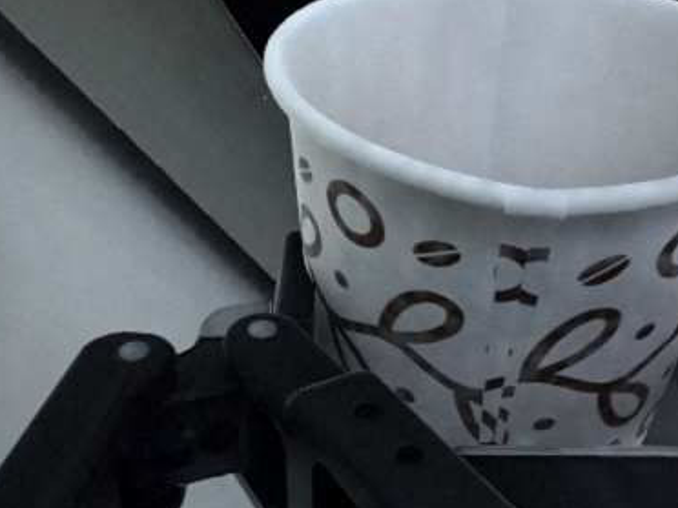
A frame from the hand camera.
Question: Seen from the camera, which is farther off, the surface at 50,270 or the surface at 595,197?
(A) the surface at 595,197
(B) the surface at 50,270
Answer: (B) the surface at 50,270

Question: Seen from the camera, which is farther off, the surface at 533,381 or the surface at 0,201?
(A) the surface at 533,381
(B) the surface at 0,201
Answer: (B) the surface at 0,201

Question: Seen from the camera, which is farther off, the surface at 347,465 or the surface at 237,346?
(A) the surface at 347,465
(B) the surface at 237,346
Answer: (B) the surface at 237,346

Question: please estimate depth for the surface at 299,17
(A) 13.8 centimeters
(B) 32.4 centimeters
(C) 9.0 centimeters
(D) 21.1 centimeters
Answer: (A) 13.8 centimeters

